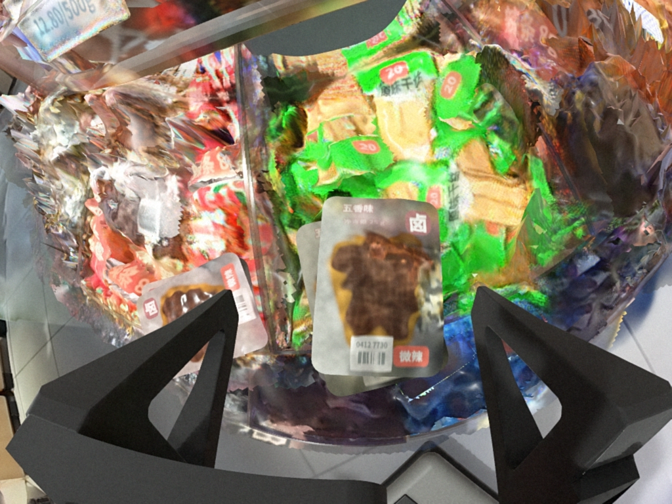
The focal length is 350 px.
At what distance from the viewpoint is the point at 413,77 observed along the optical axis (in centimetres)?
24.5

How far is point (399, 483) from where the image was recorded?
0.801m

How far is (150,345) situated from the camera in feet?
0.240

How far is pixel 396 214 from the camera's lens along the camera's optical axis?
21.7 centimetres

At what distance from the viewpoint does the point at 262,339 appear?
9.55 inches

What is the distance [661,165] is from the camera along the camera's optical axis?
138 mm

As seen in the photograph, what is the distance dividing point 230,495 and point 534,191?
0.159 m

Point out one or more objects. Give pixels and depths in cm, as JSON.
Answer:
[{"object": "snack packet", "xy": [165, 204], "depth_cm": 25.4}, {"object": "green packet", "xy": [346, 161], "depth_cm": 23.9}]

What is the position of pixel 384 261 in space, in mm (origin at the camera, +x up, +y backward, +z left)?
(-6, -204, -29)

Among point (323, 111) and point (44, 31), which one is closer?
point (44, 31)

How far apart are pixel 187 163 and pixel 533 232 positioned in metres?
0.256

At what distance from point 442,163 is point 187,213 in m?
0.209

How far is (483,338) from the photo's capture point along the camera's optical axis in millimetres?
106

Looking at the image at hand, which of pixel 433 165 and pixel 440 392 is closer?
pixel 433 165

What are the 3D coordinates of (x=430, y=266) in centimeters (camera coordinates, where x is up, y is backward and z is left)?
(-0.9, -20.6, -5.8)

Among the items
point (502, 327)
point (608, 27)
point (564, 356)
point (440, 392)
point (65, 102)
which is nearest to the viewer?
point (564, 356)

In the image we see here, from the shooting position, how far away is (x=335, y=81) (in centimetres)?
27.0

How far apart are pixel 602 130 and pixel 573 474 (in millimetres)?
232
